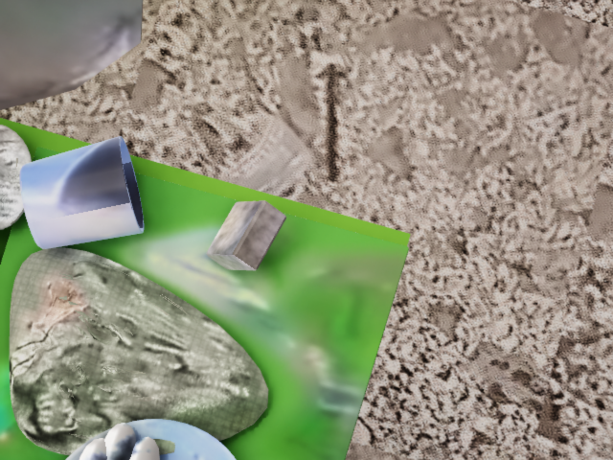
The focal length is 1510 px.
The light blue cup @ x=94, y=175 is at a depth of 1.41 m.
The z-distance from the camera to pixel x=237, y=403 is 1.42 m.
The distance of the light blue cup @ x=94, y=175 from pixel x=246, y=303 is about 0.19 m.
The distance separating pixel x=291, y=431 and the grey-green cloth @ x=119, y=353 is roughly 0.18 m.
Along the camera's viewing axis, the grey-green cloth @ x=119, y=353 is 1.42 m out.
The camera is separated from pixel x=60, y=168 by 1.42 m.
Relative to the camera, pixel x=246, y=303 sits at a depth of 1.47 m.
